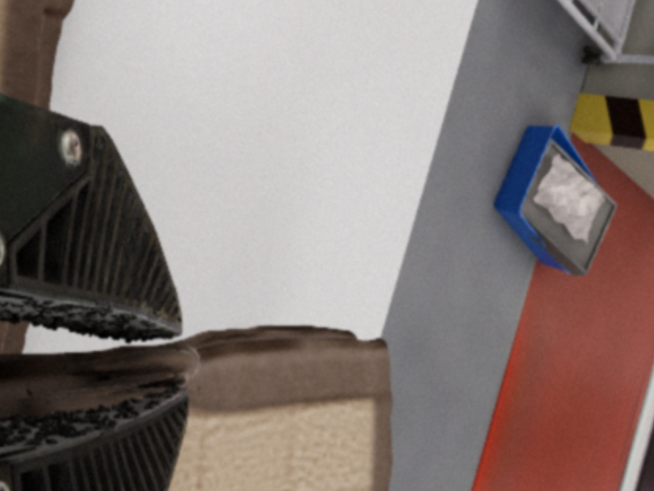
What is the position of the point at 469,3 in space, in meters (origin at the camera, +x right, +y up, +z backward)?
(0.079, 0.130, -0.567)

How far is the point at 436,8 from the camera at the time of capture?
0.55 meters

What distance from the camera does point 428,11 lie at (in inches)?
21.37

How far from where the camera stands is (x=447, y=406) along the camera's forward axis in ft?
6.80

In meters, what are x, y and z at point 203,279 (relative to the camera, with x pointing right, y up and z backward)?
(-0.050, -0.015, -0.462)

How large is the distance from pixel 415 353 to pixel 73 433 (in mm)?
1823

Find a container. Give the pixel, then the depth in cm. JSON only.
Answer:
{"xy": [552, 206], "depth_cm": 207.2}

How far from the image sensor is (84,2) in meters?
0.40

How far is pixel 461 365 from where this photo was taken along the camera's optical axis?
2087 millimetres

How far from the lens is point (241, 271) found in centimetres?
47.7

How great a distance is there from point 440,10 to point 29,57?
259mm

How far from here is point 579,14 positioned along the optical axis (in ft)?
6.68

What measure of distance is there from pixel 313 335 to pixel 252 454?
43 millimetres

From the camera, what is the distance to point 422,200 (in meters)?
1.90
